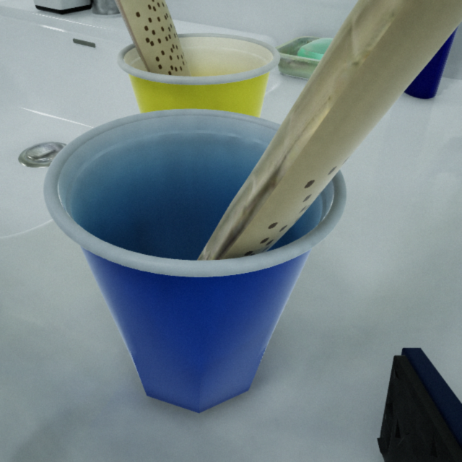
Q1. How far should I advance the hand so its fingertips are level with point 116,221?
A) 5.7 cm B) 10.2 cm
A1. A

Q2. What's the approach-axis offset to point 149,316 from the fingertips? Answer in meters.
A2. 0.016 m

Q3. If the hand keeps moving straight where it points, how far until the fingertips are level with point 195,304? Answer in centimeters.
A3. 1.1 cm

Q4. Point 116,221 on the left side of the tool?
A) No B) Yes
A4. B

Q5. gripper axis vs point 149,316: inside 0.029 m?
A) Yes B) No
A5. A

